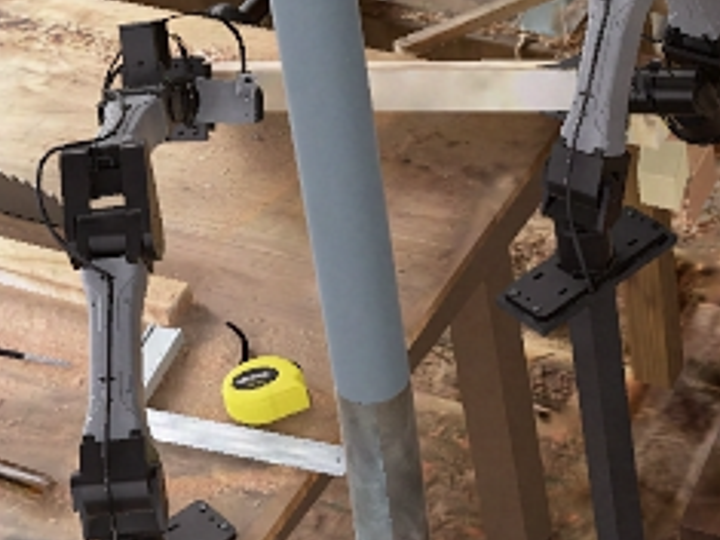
the grey metal try square at x=182, y=424 depth estimate (feet) ... 8
the point at x=430, y=90 distance from viewpoint (feet) ... 9
the yellow tape measure at x=249, y=385 depth (feet) ... 8
the point at x=608, y=412 depth from viewpoint (feet) ... 9
